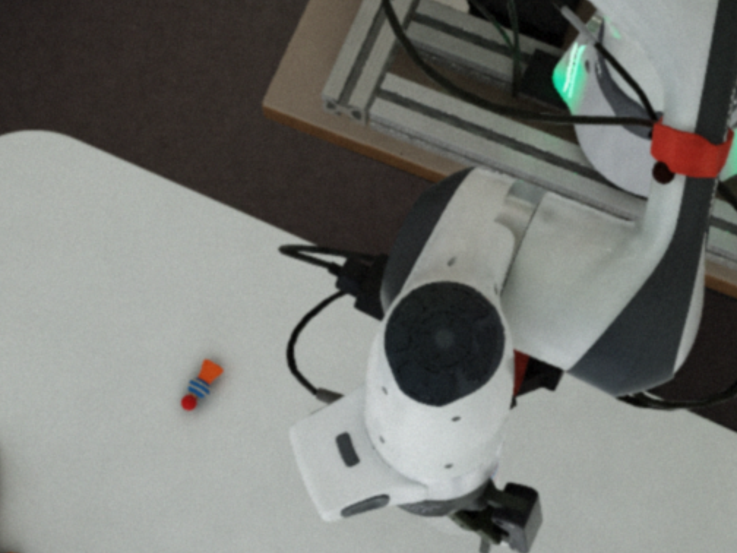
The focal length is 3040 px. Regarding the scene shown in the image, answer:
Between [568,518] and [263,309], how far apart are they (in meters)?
0.286

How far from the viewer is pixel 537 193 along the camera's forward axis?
181.0cm

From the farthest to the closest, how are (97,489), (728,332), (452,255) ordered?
(728,332)
(97,489)
(452,255)

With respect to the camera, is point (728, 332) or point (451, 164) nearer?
point (451, 164)

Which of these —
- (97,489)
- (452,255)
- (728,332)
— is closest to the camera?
(452,255)

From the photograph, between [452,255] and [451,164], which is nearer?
[452,255]

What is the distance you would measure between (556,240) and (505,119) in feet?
2.085

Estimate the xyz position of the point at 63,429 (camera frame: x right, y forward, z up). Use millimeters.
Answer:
(-233, 2329, -117)

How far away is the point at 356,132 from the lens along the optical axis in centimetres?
245.2

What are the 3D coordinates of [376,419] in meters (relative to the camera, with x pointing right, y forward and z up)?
(0.005, 1.793, -0.084)

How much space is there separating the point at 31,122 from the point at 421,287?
153.7 cm

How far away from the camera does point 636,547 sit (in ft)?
7.524

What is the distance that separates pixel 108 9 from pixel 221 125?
18.2cm

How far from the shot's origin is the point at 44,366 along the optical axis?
2346mm

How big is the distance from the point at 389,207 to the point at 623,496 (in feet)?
3.030

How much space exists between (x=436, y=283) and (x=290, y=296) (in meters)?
0.630

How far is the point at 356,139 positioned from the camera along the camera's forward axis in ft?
8.040

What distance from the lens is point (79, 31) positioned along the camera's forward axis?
325.2 cm

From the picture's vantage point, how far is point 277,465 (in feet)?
7.603

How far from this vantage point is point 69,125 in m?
3.217

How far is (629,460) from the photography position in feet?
7.599

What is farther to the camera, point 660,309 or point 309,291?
point 309,291

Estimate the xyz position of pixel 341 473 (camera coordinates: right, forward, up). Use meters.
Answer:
(-0.016, 1.855, -0.120)
